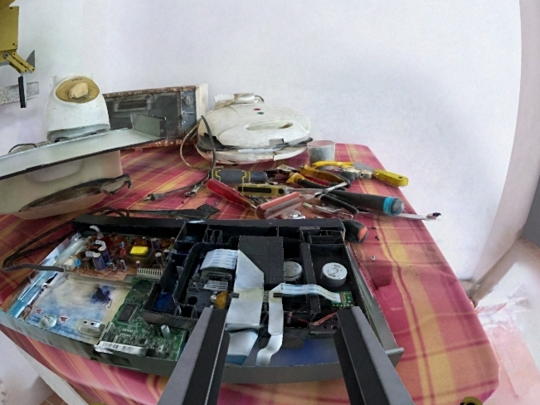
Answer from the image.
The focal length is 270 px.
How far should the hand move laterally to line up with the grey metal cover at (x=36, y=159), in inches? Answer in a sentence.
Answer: The lateral shift required before the jaws line up with the grey metal cover at (x=36, y=159) is 15.1 in left.
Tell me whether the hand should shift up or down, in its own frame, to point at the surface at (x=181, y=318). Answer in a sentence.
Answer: In the gripper's own frame, pointing straight at the surface at (x=181, y=318) requires the gripper to move down.
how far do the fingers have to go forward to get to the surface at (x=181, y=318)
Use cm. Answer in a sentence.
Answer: Measured along the approach axis, the fingertips are short of the surface at (x=181, y=318) by 4.4 cm.
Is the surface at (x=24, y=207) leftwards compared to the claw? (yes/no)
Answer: yes
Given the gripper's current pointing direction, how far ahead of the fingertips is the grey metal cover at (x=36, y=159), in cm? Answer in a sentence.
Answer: Looking down the gripper's axis, the fingertips are behind the grey metal cover at (x=36, y=159) by 20.3 cm.
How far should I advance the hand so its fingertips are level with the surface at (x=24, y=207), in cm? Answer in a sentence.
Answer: The approach depth from the fingertips to the surface at (x=24, y=207) is about 18.3 cm.
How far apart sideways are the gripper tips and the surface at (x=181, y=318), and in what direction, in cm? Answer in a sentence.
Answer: I need to move sideways to line up with the surface at (x=181, y=318), and the move is 7.5 cm left.
